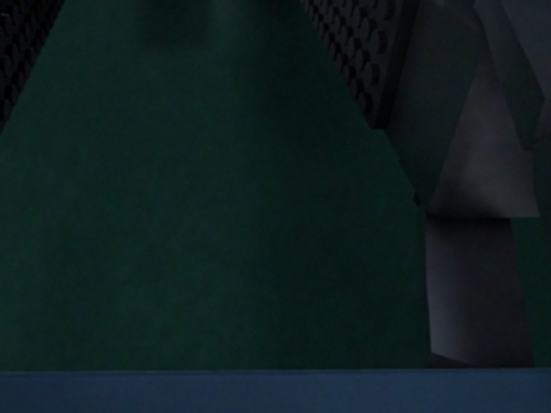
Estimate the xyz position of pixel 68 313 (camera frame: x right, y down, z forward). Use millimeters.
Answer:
(-63, 31, 151)

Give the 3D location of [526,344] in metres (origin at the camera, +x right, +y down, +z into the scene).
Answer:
(0.021, 0.011, 0.055)

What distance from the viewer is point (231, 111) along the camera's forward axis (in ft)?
0.56

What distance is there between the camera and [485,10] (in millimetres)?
50

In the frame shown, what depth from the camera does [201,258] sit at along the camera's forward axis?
0.16 meters

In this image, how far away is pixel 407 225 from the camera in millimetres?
173

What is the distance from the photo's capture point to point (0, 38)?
60mm

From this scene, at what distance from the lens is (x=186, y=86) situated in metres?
0.17

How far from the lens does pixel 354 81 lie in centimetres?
7.5

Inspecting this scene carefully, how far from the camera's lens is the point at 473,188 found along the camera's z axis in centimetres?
6.2

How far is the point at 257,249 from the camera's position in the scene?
0.16 meters

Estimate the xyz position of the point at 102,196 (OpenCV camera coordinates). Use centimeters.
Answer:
(-5.6, -0.3, 15.8)
